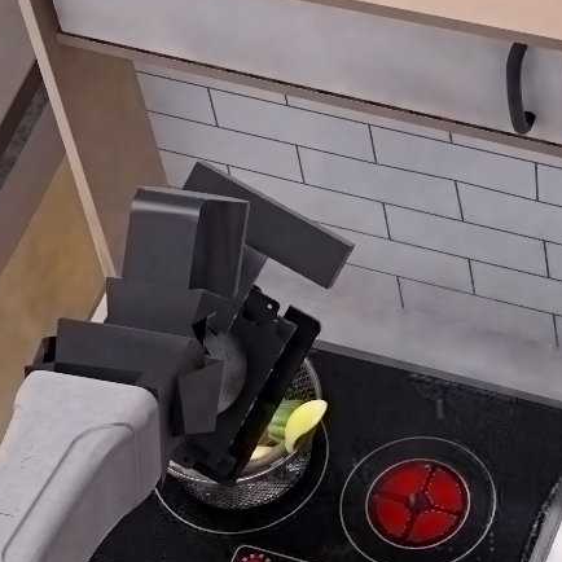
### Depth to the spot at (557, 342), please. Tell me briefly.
Roughly 1.89 metres from the viewpoint.

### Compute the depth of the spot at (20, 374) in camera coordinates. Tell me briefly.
Close to 1.88 metres.

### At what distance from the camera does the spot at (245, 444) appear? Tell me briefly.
1.67 metres from the camera.

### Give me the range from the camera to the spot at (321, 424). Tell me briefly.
Depth: 1.88 metres.

